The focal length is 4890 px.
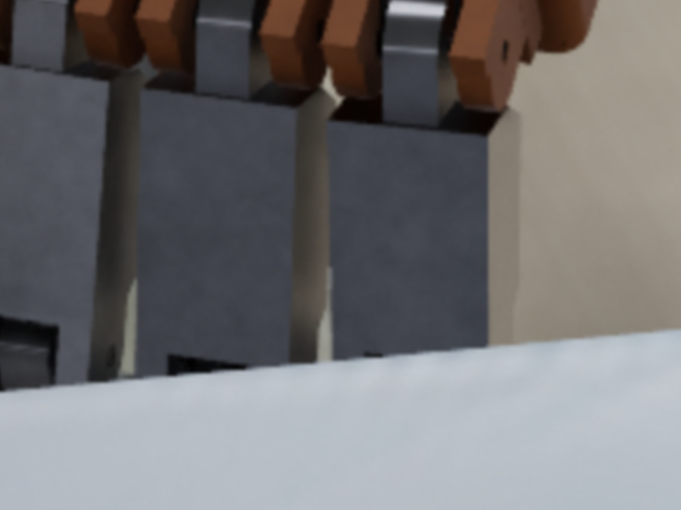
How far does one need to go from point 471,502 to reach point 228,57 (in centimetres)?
18.4

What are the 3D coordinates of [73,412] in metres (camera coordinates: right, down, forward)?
(-0.042, 0.025, 0.768)

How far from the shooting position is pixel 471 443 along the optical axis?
76.4 centimetres

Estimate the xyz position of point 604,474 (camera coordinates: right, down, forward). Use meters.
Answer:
(0.041, 0.034, 0.760)

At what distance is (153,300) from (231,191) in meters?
0.03

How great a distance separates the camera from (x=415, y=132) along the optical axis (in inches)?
35.88

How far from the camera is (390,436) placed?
2.509ft

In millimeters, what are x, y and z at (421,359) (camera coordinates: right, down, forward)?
(13, 17, 775)

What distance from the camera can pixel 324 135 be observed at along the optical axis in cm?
93.6

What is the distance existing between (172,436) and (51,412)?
0.02 m

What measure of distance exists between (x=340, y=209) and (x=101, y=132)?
0.157 ft

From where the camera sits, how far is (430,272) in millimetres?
923

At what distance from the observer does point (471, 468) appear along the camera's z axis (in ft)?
2.50

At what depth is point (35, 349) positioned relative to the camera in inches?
37.30

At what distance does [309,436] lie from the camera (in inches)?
30.11

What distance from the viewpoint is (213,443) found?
2.506ft
